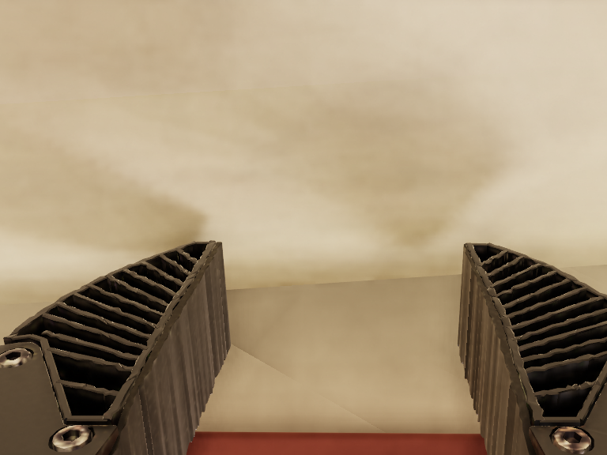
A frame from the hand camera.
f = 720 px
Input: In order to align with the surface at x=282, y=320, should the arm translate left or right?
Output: left
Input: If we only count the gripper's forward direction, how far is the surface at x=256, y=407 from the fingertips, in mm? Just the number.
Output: 11
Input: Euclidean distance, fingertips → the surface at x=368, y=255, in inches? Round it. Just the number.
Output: 1
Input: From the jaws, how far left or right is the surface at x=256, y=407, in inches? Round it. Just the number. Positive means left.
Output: 1
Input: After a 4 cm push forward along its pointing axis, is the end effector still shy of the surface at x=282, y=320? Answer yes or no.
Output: no
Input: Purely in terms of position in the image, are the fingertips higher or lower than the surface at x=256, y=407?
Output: higher
